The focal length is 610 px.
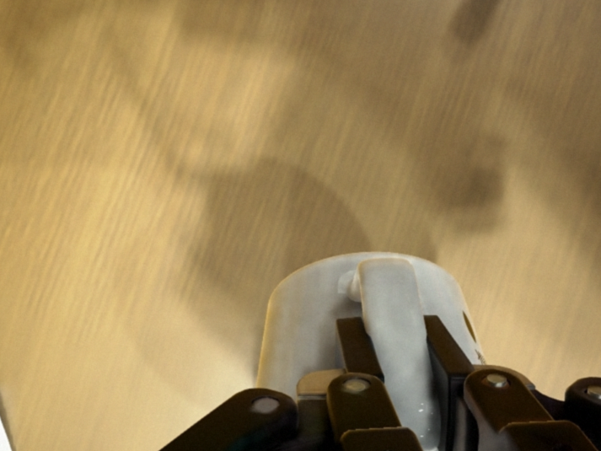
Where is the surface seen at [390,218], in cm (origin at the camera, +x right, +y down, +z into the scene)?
(4.4, -0.3, 29.9)

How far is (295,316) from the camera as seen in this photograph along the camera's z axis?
0.207m

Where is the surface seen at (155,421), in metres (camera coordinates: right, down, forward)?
(-0.070, 0.094, 0.295)

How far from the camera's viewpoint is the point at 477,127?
301 mm

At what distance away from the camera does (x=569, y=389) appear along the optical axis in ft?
0.400

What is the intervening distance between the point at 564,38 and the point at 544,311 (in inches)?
5.28

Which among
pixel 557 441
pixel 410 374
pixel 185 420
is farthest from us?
pixel 185 420

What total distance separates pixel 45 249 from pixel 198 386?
100 millimetres

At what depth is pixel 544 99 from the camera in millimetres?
301

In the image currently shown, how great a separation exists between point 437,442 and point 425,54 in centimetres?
21.2

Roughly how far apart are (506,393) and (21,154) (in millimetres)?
260

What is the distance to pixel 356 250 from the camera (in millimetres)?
298

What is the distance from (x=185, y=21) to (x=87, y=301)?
145 mm

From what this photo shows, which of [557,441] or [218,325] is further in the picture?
[218,325]

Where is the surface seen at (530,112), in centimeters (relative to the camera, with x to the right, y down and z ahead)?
(11.3, -5.5, 30.1)

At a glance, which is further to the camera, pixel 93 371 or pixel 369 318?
pixel 93 371

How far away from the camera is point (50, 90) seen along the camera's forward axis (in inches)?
11.81

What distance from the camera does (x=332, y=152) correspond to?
30.0cm

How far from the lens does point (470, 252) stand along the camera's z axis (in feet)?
0.980

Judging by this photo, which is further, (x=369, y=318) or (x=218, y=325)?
(x=218, y=325)

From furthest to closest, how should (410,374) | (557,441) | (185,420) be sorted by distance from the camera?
1. (185,420)
2. (410,374)
3. (557,441)

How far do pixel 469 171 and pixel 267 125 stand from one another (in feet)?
0.331

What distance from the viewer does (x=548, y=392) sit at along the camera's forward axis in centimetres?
29.7
